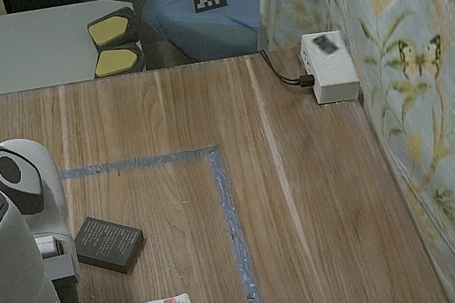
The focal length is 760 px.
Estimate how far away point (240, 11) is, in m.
2.253
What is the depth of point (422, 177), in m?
0.944
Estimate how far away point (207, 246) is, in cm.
114.5
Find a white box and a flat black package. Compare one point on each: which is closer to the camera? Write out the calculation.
White box: pixel (343, 76), depth ≈ 129.5 cm
Flat black package: pixel (110, 243), depth ≈ 112.7 cm
Depths: 112.7 < 129.5
Answer: flat black package
